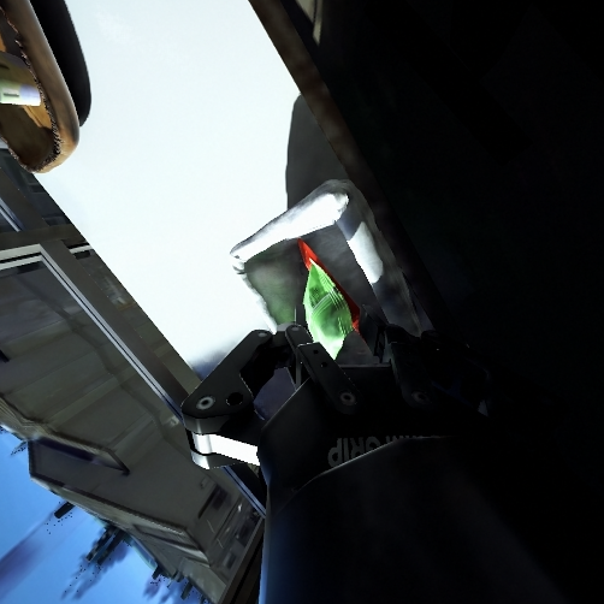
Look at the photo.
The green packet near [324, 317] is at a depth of 0.197 metres.
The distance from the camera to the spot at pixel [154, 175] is 0.341 metres.
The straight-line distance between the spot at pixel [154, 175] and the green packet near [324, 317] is 0.367 metres.
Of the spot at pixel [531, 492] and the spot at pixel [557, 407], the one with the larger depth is the spot at pixel [557, 407].
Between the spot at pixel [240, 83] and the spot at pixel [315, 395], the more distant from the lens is the spot at pixel [240, 83].
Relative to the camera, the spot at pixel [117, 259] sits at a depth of 0.539 metres.
